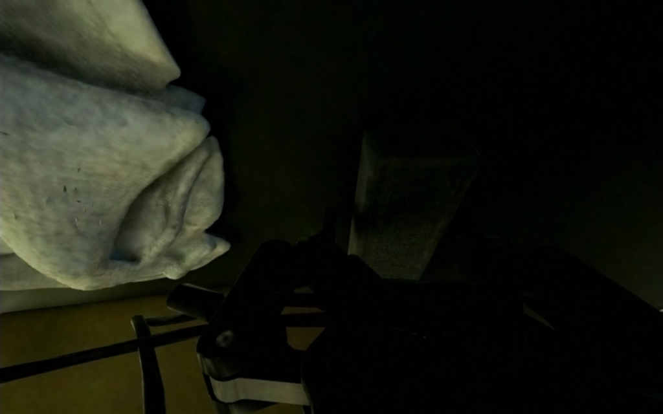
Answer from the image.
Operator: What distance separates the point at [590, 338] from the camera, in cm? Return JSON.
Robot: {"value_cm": 9.6}
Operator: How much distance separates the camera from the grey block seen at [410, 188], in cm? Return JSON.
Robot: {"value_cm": 12.8}
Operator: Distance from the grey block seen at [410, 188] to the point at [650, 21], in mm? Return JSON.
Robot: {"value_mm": 112}
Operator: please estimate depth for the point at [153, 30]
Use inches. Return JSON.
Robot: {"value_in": 3.6}
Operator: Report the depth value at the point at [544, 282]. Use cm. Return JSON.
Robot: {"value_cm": 11.4}
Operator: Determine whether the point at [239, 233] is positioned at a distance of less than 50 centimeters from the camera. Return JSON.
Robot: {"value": true}
